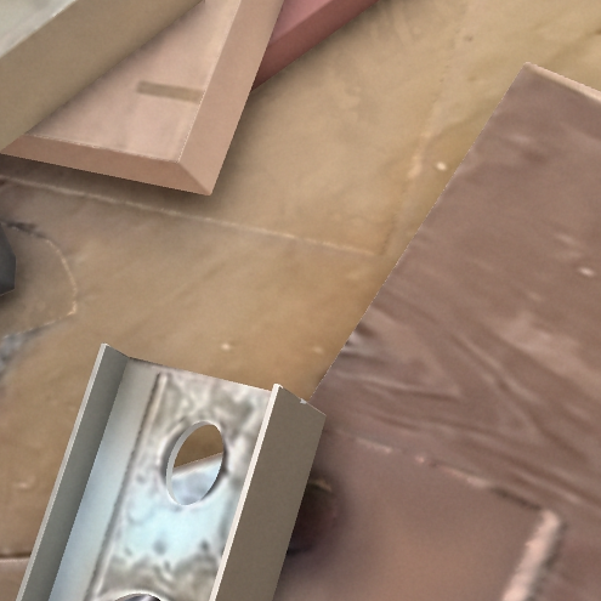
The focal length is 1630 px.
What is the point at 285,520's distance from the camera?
13.70 inches

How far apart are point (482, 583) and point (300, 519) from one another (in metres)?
0.04

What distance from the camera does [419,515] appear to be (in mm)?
350

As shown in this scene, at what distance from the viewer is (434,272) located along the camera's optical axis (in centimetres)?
37.1

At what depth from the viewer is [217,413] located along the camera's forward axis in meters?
0.36

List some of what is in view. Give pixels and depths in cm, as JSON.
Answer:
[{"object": "metal channel bar", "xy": [160, 550], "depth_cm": 35.6}]

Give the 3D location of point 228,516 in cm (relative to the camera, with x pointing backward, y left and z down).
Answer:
(-34.8, 1.5, 4.6)

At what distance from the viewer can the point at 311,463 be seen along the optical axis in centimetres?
35.4

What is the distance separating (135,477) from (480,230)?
0.10 m

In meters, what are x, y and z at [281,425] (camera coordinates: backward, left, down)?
(-0.341, 0.004, 0.026)

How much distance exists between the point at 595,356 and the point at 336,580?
0.243ft

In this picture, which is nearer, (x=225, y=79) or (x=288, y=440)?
(x=288, y=440)

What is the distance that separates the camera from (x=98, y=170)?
43.7 cm

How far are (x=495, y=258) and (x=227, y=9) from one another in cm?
10.5

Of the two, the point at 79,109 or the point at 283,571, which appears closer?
the point at 283,571

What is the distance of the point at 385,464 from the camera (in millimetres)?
357

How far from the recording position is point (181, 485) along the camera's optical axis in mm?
401

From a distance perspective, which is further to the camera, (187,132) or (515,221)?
(187,132)
